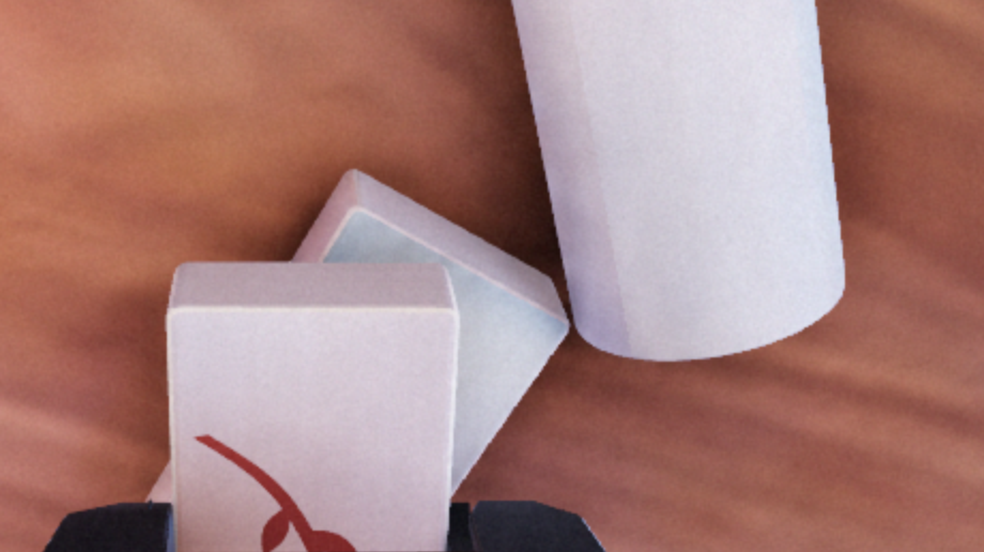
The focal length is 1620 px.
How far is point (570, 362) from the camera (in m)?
0.20
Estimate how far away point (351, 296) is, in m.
0.17
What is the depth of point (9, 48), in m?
0.18
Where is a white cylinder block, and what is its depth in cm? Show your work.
Location: (694, 262)
Endpoints: (532, 103), (821, 72)
Apparent span = √((821 − 532)² + (103 − 72)²) = 291 px
Physical span ≈ 2.9 cm
Distance from the camera = focal length × physical span / apparent span = 1620 × 2.9 / 291 = 16.1 cm
